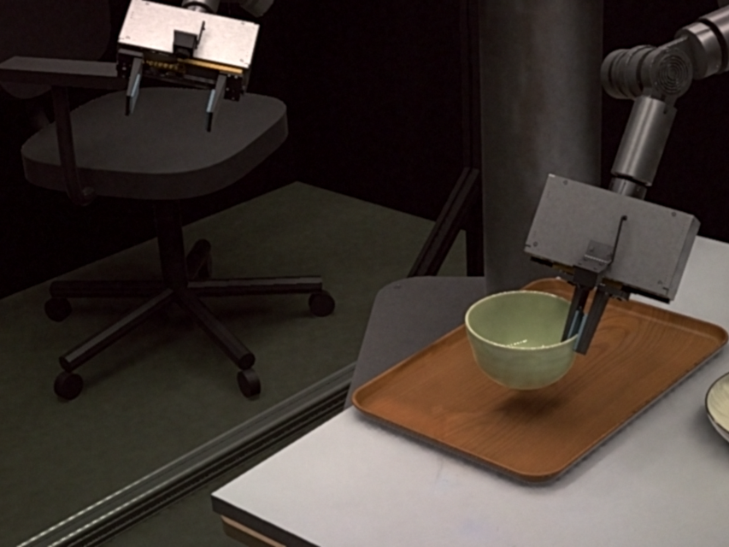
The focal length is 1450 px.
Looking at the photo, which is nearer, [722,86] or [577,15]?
[577,15]

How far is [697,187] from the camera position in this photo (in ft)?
10.050

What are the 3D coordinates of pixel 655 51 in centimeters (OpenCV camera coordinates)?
(29.0, -22.2, 145.3)

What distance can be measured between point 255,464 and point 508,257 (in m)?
0.909

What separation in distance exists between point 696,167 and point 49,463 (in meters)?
1.449

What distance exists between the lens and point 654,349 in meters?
1.620

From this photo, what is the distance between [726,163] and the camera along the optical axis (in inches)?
118.46

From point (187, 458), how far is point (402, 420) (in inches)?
45.60

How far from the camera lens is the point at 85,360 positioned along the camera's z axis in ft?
9.543

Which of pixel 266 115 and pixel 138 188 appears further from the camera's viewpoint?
pixel 266 115

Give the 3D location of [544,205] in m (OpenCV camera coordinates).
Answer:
(0.182, -0.068, 1.464)

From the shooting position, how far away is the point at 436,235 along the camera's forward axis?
294.6 centimetres

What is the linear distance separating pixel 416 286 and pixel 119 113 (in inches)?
38.16

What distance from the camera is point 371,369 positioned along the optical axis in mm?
2101

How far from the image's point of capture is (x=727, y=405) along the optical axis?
148.7cm

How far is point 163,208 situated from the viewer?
9.773 feet

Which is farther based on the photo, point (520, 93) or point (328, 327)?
point (328, 327)

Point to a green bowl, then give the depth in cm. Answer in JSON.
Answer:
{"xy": [533, 332], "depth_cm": 153.6}
